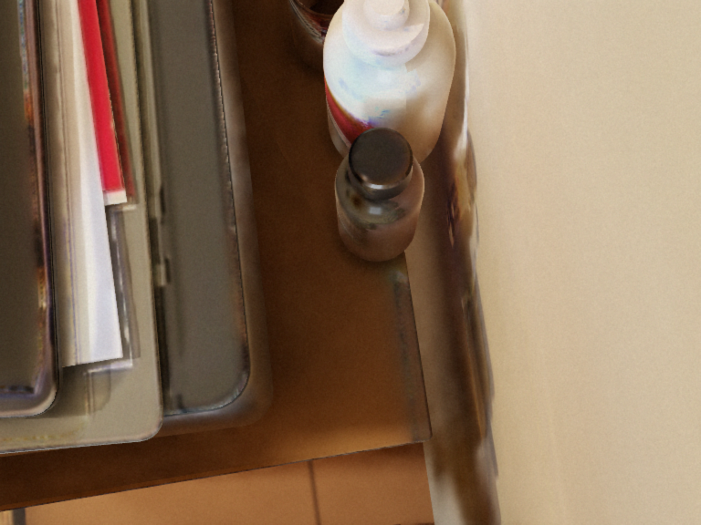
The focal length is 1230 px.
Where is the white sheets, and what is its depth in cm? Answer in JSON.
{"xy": [88, 144], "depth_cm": 57.0}
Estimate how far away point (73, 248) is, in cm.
56.1
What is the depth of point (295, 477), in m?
1.457
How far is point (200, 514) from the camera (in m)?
1.450
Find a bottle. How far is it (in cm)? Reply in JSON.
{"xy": [365, 229], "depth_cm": 63.9}
